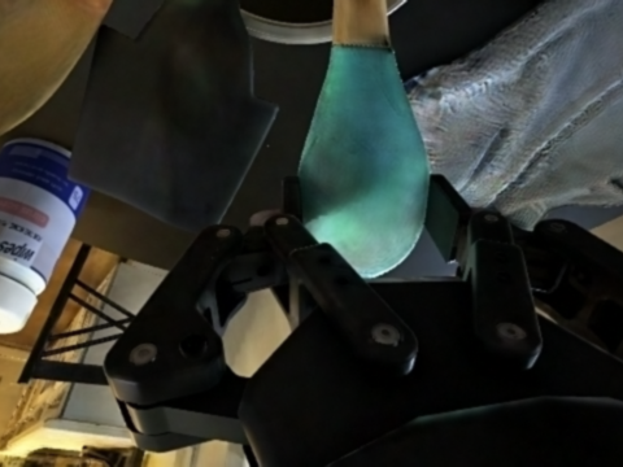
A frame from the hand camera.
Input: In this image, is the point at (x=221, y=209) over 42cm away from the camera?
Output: No.
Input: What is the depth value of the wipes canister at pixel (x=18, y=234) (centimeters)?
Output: 39.2cm.
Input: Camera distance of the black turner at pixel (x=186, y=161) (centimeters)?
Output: 19.4cm.
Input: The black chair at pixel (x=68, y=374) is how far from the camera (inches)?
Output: 38.3in.
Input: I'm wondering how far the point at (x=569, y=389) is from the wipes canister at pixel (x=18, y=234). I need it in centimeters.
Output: 47.9cm.
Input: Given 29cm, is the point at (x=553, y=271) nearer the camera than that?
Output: Yes.
